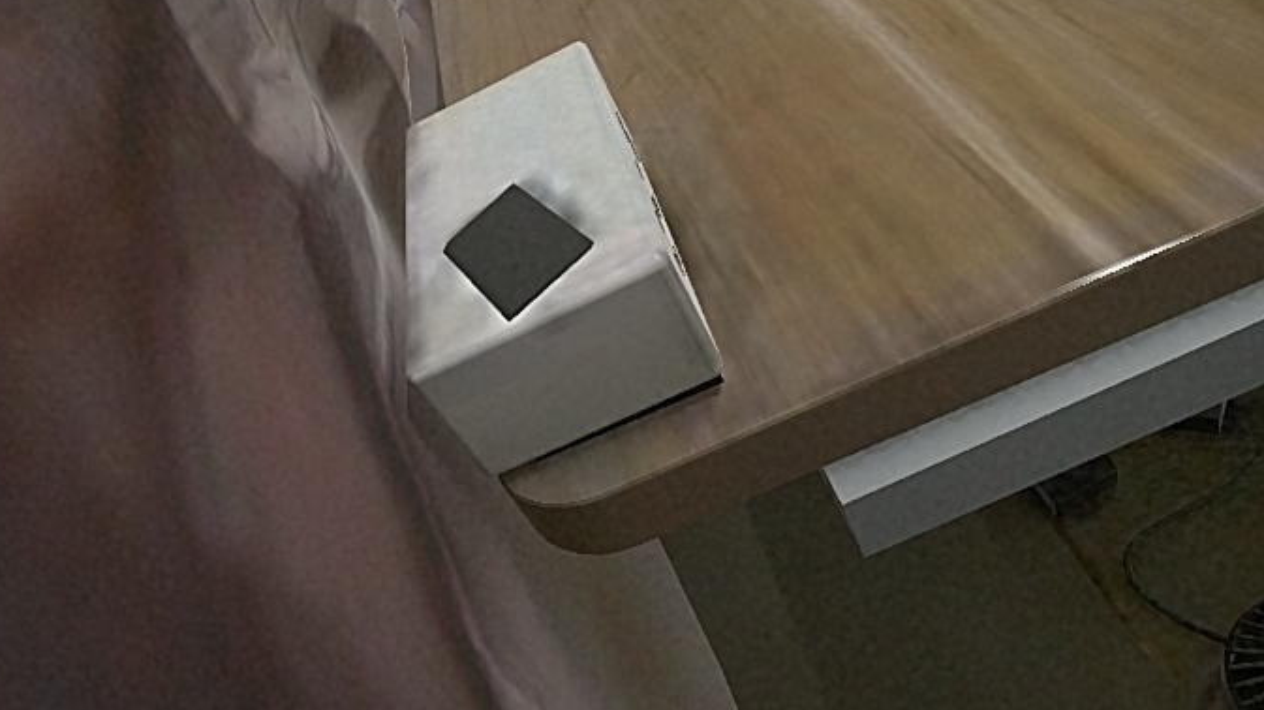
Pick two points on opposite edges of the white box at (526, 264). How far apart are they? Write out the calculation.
Actual span ≈ 7.3 cm
Edge pixels: (406, 316), (658, 208)
Apparent span = √((658 − 406)² + (316 − 208)²) = 274 px
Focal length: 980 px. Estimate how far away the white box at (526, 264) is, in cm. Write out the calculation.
Depth = focal length × actual span / apparent span = 980 × 7.3 / 274 = 26.1 cm
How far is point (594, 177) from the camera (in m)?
0.27
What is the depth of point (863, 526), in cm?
25.6
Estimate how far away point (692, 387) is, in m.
0.26
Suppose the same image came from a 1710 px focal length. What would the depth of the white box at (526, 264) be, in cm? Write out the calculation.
Depth = focal length × actual span / apparent span = 1710 × 7.3 / 274 = 45.6 cm
